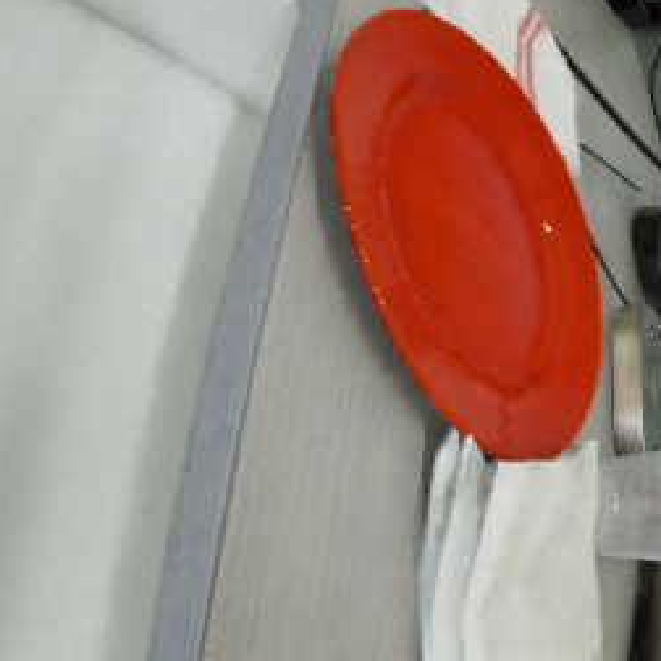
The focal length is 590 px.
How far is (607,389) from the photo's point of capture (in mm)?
428

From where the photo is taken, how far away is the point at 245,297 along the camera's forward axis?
226mm

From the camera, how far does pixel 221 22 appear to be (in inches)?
15.48

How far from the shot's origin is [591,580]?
312mm

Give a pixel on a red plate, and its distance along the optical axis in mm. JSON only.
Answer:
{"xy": [431, 140], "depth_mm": 308}

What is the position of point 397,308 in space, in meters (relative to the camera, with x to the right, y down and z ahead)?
(0.026, -0.009, 0.226)

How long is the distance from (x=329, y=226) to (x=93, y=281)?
0.615 feet

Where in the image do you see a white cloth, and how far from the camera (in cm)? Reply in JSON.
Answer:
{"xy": [486, 633], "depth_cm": 23.3}

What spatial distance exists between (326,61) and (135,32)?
0.756ft

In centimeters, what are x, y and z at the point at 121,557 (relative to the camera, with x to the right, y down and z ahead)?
(-12.9, 13.7, 32.6)

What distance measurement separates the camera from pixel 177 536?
199mm

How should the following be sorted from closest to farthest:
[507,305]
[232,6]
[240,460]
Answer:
[240,460], [507,305], [232,6]

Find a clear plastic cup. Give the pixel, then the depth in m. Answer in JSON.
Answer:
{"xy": [630, 494], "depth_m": 0.330}

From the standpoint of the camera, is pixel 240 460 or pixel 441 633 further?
pixel 441 633

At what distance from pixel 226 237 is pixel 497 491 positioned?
286 mm

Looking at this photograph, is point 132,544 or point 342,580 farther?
point 132,544

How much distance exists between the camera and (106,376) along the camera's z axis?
13.65 inches

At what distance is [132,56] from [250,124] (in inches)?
4.55

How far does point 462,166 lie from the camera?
32.5 cm

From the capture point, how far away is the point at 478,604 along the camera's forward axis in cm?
23.1
